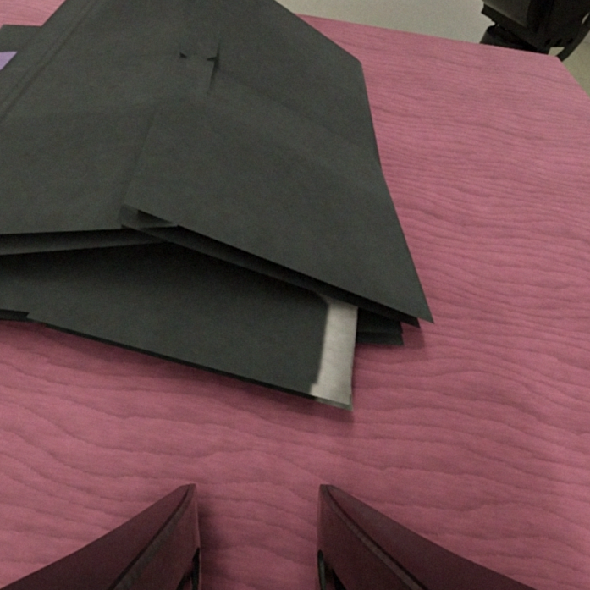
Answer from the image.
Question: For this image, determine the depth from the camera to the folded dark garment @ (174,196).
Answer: About 7.3 cm

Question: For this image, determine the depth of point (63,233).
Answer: About 7.3 cm

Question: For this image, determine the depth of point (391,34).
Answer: About 28.0 cm

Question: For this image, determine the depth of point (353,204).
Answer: About 11.5 cm

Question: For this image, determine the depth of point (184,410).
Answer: About 8.4 cm

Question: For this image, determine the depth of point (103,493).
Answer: About 6.9 cm

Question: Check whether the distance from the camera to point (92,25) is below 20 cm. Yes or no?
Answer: Yes

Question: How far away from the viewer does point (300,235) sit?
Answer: About 8.9 cm

